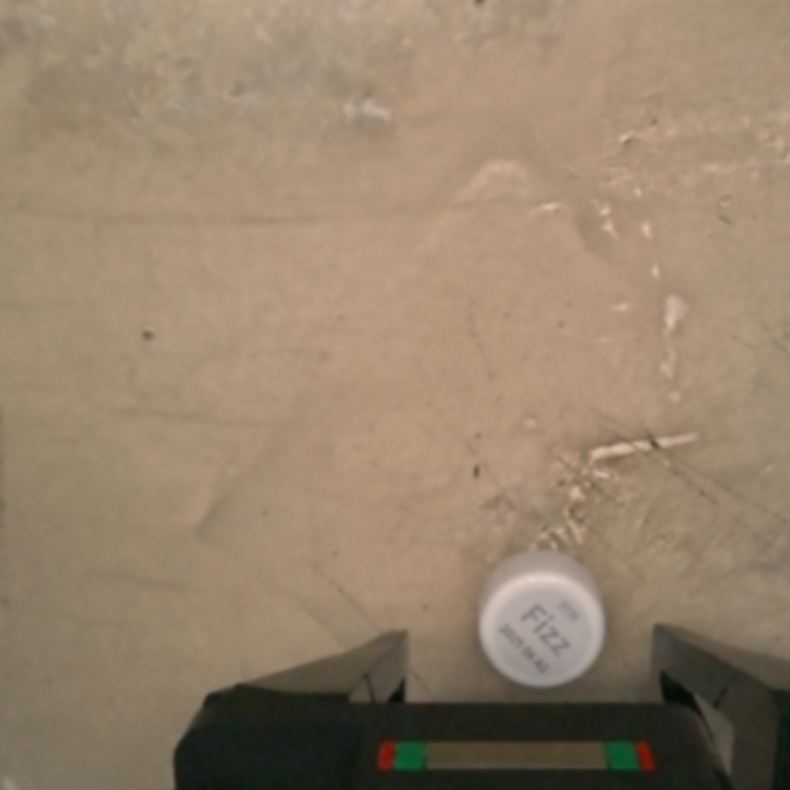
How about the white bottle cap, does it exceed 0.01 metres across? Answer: Yes
